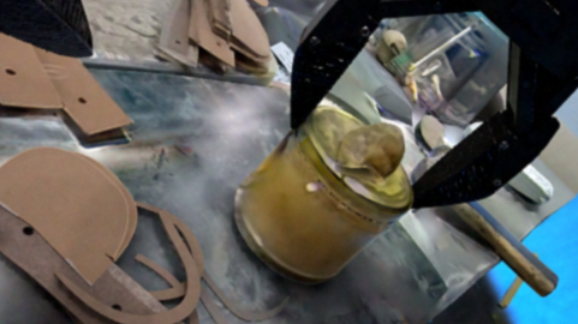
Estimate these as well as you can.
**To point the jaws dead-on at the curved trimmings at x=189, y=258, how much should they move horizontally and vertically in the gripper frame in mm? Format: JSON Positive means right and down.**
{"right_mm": 9, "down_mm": 35}

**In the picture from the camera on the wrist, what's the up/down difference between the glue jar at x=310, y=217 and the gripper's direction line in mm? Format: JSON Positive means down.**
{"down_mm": 14}

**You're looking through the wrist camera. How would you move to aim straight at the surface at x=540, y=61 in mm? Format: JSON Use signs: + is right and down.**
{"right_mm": 179, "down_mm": -60}

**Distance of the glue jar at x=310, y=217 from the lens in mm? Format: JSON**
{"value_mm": 287}

